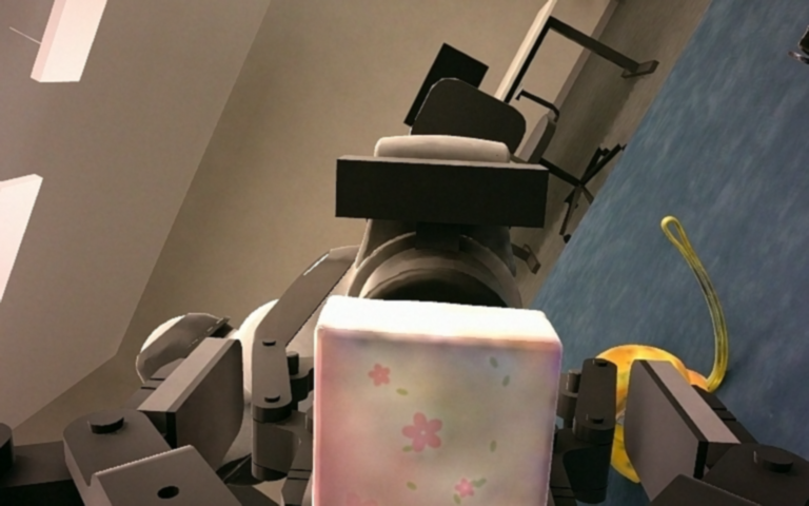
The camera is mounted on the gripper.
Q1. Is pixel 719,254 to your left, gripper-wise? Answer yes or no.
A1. no

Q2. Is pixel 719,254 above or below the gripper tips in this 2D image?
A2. above

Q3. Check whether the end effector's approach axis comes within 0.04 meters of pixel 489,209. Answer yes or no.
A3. yes

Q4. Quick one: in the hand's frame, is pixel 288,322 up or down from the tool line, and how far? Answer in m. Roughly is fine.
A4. 0.07 down

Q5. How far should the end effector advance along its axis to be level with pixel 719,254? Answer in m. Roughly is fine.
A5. 0.32

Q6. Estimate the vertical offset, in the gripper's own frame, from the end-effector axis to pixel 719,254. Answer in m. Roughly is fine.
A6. 0.05 down

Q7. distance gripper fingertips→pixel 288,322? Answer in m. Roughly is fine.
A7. 0.25

